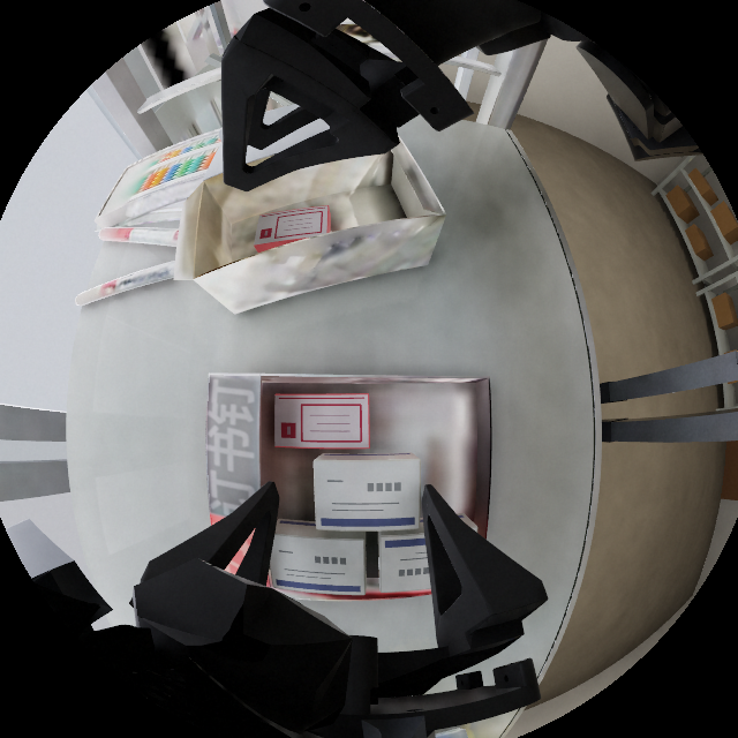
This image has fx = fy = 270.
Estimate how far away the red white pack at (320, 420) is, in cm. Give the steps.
Physical span ~ 5.3 cm
Opposite edges: (274, 420), (368, 420)
Span in the image = 368 - 274 = 94 px
Depth = focal length * physical span / span in the image = 270 * 5.3 / 94 = 15.2 cm
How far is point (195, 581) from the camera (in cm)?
1.1
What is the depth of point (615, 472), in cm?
98.2
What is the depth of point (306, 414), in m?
0.15
